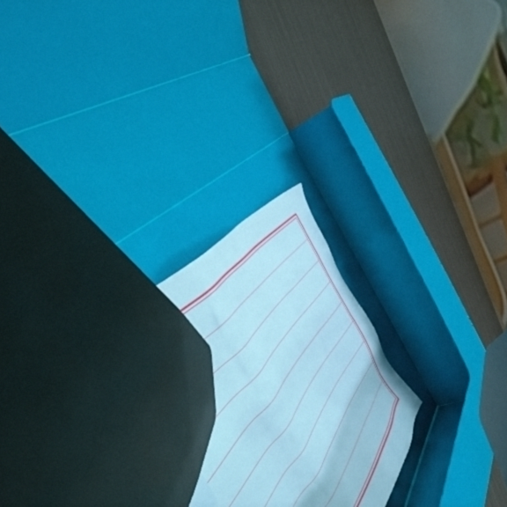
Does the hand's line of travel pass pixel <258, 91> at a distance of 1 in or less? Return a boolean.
false
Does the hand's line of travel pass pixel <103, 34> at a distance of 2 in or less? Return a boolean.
false
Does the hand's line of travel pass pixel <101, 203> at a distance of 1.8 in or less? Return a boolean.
false
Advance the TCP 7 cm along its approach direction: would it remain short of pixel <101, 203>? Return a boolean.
true
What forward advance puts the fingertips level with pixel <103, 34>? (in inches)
8.3 in
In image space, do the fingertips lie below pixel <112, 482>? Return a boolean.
false
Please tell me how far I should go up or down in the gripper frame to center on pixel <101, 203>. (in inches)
down 0.8 in
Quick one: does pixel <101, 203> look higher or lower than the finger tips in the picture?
higher
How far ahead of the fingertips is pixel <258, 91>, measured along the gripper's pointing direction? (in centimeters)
31.8 cm
